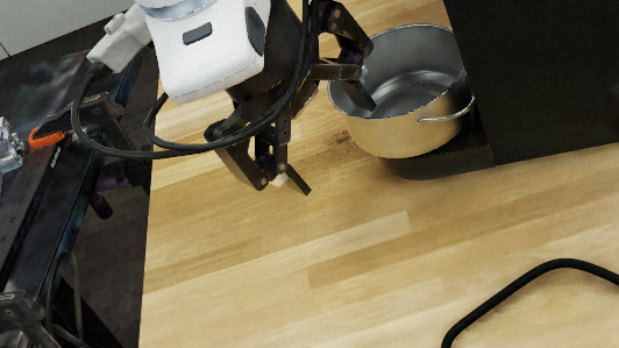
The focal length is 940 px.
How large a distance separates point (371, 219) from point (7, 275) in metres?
0.356

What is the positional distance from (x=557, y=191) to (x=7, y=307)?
46.4 cm

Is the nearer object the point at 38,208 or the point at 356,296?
the point at 356,296

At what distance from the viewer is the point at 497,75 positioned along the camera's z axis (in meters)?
0.709

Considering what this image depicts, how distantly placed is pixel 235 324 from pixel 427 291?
0.160 metres

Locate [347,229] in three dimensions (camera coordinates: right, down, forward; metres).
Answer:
(0.032, 0.047, 0.790)

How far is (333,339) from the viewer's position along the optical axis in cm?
71.4

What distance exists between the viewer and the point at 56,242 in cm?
90.4

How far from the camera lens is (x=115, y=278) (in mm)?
1995

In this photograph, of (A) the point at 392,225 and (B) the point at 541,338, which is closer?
(B) the point at 541,338

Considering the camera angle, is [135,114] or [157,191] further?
[135,114]

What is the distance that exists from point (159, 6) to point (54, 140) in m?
0.455

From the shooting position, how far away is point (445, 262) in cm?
72.7

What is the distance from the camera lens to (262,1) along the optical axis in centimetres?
60.0

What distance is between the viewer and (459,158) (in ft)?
2.538

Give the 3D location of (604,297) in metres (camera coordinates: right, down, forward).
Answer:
(0.207, 0.086, 0.654)

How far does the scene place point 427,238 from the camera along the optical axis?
2.466 feet

